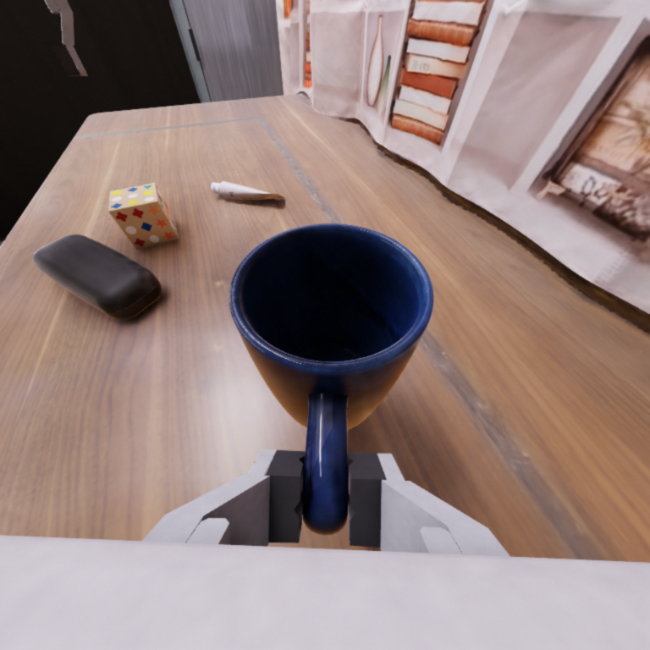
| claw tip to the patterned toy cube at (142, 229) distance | 38.9 cm. |
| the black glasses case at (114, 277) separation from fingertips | 29.6 cm. |
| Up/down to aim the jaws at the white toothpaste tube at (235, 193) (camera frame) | Up. |
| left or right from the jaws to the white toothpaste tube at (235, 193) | Left. |
